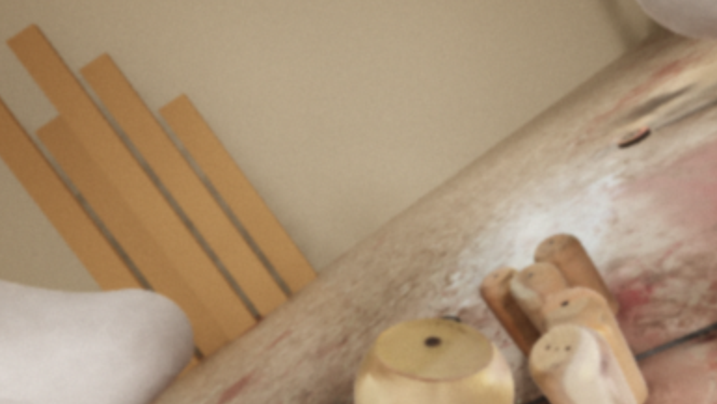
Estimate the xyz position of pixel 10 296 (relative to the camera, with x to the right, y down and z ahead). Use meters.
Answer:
(-0.265, 0.079, 0.335)

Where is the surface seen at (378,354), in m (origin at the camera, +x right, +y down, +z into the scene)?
(0.011, 0.060, 0.137)

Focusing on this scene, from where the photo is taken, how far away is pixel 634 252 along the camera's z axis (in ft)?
1.717

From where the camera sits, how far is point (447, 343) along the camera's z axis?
0.458 ft

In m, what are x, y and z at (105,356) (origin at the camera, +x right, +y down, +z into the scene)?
(-0.193, 0.127, 0.321)

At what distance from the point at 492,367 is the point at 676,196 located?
2.314 ft

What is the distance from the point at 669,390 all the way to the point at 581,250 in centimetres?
18.2

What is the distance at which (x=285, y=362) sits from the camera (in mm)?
1263

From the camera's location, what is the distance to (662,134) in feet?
2.778

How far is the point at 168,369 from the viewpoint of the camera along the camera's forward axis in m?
0.345

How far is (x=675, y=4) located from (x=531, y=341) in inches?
16.89

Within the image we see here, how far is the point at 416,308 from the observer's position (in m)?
0.923

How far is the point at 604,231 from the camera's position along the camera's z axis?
0.635m

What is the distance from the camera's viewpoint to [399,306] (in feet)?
3.332

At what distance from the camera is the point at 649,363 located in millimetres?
344
